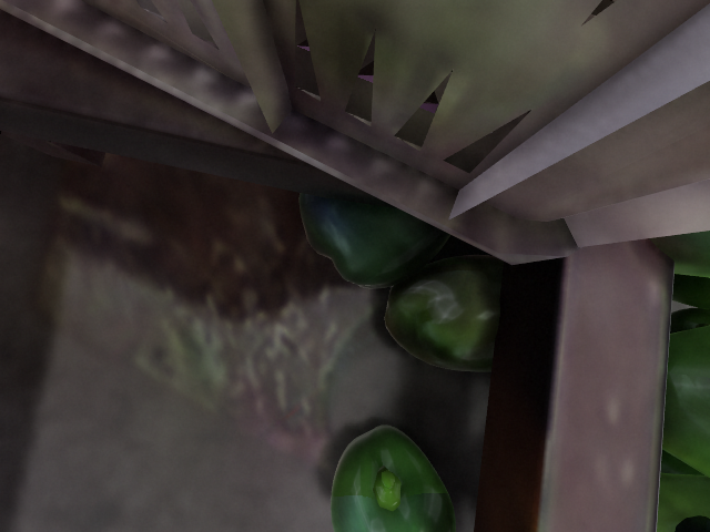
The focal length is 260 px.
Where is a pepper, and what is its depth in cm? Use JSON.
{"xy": [381, 233], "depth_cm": 14.2}
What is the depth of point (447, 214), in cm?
8.9
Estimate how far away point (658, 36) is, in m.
0.033
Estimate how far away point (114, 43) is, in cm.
8.4
